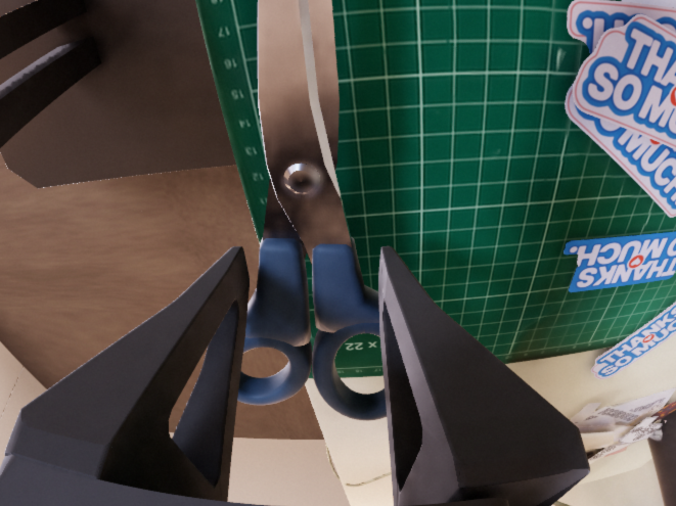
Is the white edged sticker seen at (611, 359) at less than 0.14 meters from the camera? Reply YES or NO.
NO
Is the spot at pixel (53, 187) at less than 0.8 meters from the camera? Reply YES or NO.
NO
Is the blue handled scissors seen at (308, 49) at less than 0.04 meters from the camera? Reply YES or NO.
NO
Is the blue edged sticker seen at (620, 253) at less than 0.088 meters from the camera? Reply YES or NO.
NO
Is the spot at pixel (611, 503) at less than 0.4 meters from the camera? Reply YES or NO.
NO
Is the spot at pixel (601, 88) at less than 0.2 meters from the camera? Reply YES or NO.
YES
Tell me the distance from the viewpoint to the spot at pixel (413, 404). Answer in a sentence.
The camera is 0.101 meters from the spot at pixel (413, 404).
